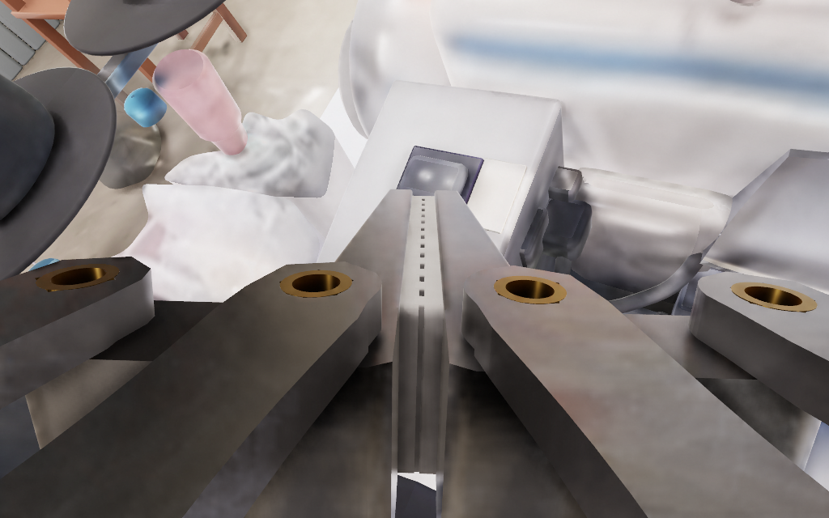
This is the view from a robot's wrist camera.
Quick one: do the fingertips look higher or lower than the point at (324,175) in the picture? The fingertips are lower in the picture.
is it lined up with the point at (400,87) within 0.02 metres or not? no
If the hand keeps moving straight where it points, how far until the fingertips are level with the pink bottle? 0.217 metres in the pointing direction.
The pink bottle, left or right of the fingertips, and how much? Approximately 0.130 metres to the left.
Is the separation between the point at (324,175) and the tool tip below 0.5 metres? yes
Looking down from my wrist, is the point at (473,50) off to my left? no
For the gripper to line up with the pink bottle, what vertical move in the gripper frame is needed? A correction of 0.021 metres up.
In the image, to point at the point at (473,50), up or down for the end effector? Move the hand up.
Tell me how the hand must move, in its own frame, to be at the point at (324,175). It's 0.071 metres to the left, 0.031 metres down and 0.258 metres forward in the gripper's frame.
